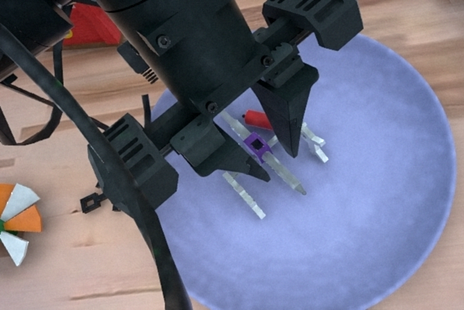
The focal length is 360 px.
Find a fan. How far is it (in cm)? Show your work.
Position in the image: (9, 204)
Opposite edges: (21, 184), (21, 262)
Size in the image = 262 - 184 = 78 px
Physical size ≈ 7.0 cm
Depth = focal length × physical size / size in the image = 360 × 7.0 / 78 = 32.3 cm
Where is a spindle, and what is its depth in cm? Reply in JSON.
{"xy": [255, 142], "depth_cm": 30.0}
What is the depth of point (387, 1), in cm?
37.1
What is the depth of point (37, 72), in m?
0.099
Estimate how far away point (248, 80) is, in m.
0.192
